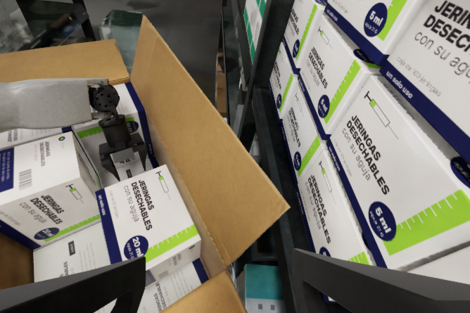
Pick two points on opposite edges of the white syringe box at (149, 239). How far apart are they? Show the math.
Physical size: about 25.5 cm
Opposite edges: (122, 180), (167, 276)
Size in the image = sqrt((167 - 122)^2 + (276 - 180)^2) = 106 px
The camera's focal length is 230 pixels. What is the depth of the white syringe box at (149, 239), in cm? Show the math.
Depth = focal length * physical size / size in the image = 230 * 25.5 / 106 = 55.3 cm
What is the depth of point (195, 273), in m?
0.58
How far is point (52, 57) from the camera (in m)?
0.70
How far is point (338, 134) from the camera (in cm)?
36.5
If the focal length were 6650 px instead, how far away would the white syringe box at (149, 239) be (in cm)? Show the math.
Depth = focal length * physical size / size in the image = 6650 * 25.5 / 106 = 1599.8 cm
